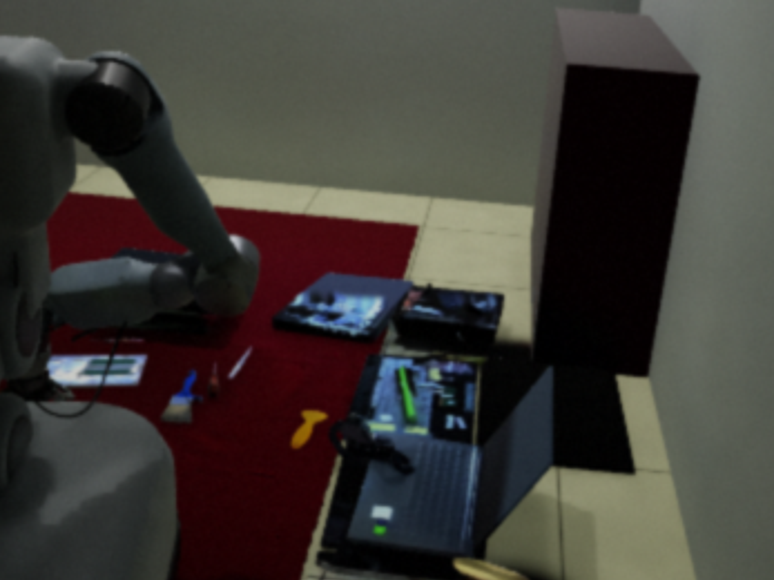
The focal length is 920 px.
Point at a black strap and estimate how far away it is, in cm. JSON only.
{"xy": [404, 462], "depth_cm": 168.2}
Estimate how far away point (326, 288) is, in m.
2.35
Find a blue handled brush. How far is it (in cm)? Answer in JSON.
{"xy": [184, 400], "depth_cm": 186.9}
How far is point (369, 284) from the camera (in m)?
2.39
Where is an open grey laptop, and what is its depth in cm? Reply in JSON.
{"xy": [453, 487], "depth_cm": 163.2}
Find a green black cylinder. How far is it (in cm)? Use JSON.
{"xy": [404, 378], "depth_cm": 197.5}
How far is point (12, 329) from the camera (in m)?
1.20
